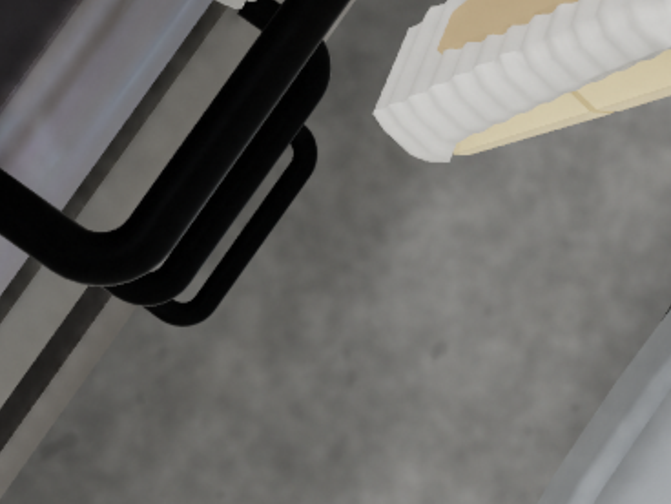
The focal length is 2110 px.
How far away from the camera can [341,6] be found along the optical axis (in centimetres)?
38.7

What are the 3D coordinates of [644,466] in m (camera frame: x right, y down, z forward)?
(0.131, 0.091, 0.895)

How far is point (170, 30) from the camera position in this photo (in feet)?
1.538

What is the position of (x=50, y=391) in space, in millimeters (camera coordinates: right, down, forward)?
(-115, 56, 847)

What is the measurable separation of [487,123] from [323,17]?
0.040m

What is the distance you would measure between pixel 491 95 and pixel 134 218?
0.233 feet

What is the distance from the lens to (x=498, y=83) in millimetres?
354

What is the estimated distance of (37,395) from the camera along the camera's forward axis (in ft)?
2.695

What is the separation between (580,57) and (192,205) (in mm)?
82

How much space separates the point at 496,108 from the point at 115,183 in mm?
277

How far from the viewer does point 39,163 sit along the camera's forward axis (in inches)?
16.72

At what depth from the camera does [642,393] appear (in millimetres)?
951

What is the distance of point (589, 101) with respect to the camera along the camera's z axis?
1.152 ft

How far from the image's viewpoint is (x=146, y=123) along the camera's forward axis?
0.599m

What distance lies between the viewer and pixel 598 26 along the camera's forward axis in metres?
0.332

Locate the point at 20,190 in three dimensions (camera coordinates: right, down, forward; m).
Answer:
(-0.057, -0.011, 0.383)

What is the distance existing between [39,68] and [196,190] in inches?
1.50

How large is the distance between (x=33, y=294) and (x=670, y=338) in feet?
1.482
